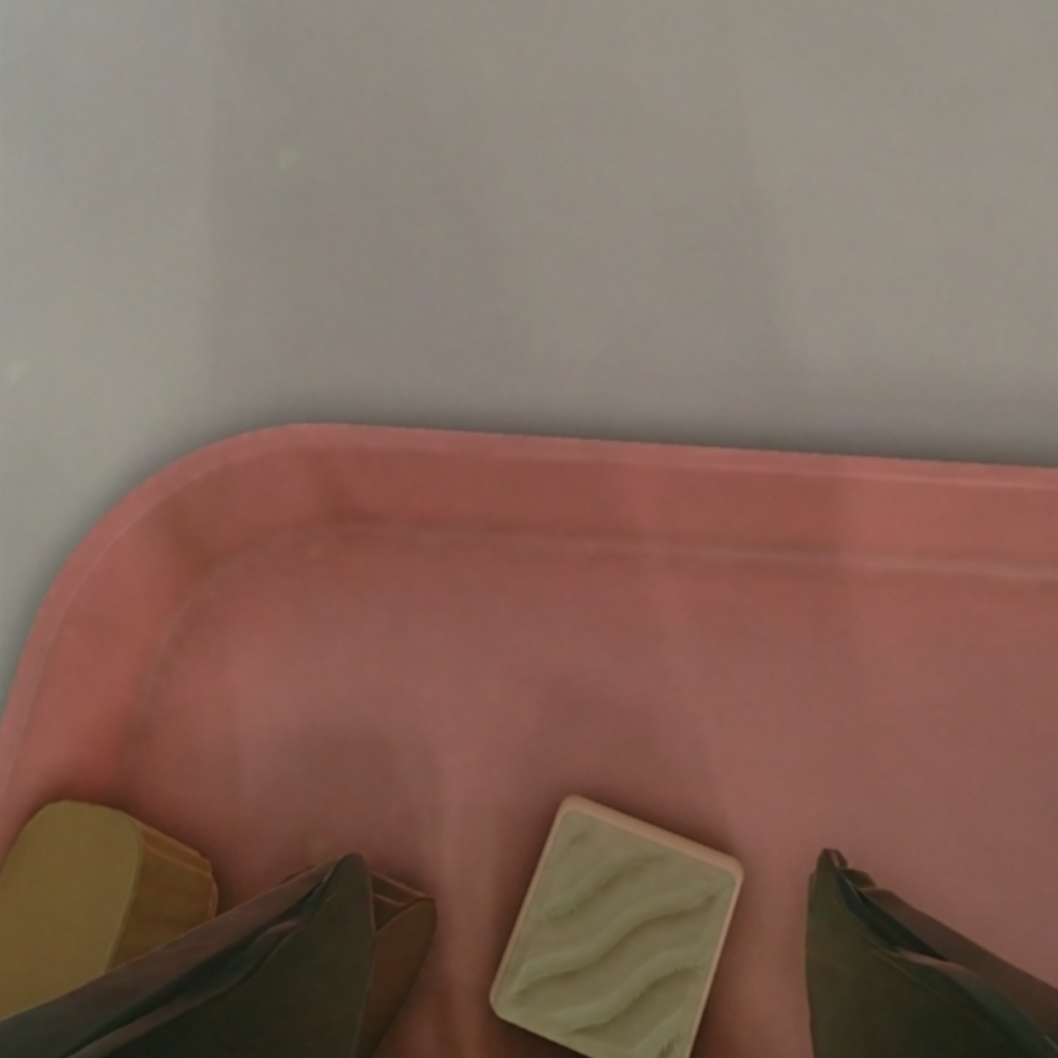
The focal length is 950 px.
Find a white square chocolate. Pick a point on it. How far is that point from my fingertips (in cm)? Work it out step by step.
Where the fingertips would meet: pixel (606, 825), depth ≈ 9.1 cm
White square chocolate: pixel (587, 959), depth ≈ 10.8 cm
Forward = object depth - fingertip depth = 10.8 - 9.1 = 1.7 cm
Right of the fingertips ≈ -0.2 cm
Down from the fingertips ≈ 2.2 cm
Total distance = √(forward² + right² + down²) = √(1.7² + (-0.2)² + 2.2²) = 2.8 cm
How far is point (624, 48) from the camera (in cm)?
18.3
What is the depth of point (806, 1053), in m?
0.117
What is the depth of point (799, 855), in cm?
12.5
